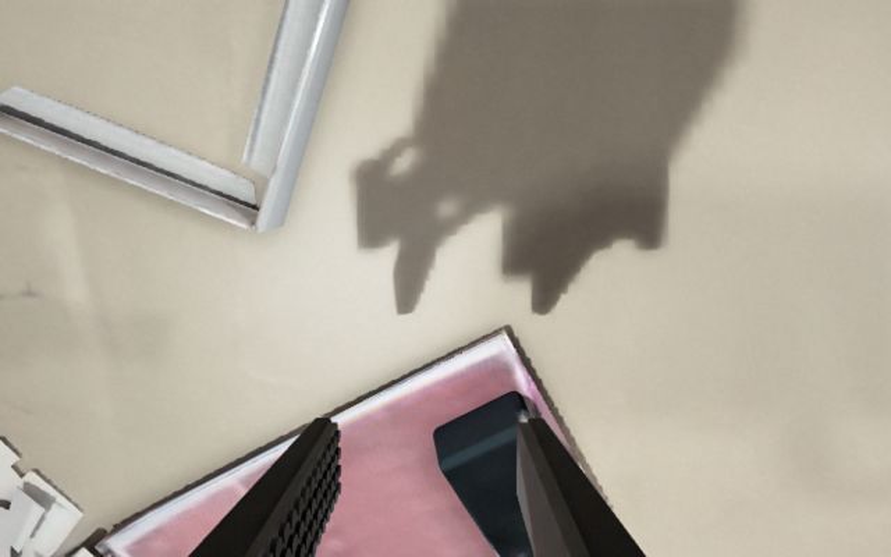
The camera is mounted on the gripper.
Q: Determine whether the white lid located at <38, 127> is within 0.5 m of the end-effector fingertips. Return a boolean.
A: True
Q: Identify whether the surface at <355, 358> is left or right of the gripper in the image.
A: Left.
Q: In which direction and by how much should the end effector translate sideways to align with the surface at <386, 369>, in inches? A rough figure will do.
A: 1 in left.
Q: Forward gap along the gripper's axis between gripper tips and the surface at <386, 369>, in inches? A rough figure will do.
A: 3 in.
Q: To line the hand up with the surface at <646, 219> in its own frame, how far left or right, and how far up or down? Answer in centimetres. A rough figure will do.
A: 9 cm right; 7 cm up.
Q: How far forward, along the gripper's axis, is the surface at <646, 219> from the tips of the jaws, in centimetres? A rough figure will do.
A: 7 cm.
